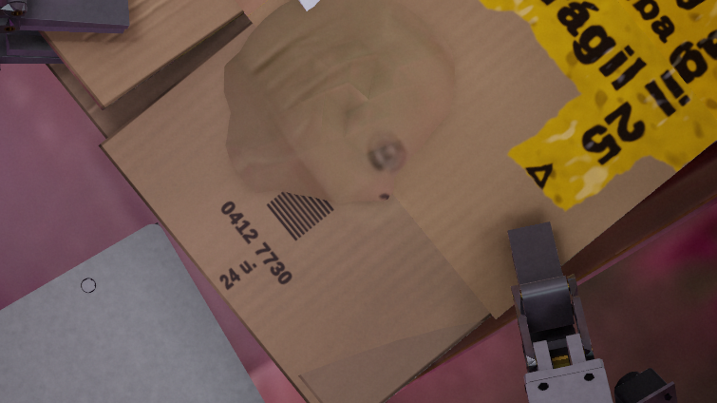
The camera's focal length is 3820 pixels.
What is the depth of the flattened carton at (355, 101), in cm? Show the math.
True span ≈ 12.0 cm
Opposite edges: (226, 101), (452, 101)
Apparent span = 452 − 226 = 226 px
Depth = focal length × true span / apparent span = 3820 × 12.0 / 226 = 202.8 cm
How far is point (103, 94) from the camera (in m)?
2.001
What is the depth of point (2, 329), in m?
2.469
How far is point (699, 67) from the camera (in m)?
2.016
